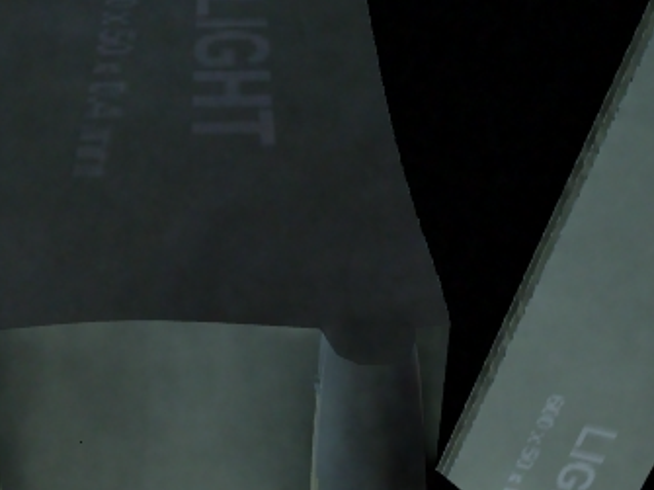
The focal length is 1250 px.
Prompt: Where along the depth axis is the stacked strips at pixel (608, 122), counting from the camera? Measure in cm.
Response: 28.8 centimetres.

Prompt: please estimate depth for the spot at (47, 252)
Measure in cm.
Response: 12.2 centimetres.

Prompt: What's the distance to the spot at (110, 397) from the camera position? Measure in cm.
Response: 11.7 centimetres.

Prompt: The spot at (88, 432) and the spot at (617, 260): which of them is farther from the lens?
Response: The spot at (617, 260).

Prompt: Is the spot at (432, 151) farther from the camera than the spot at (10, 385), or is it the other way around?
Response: The spot at (432, 151).

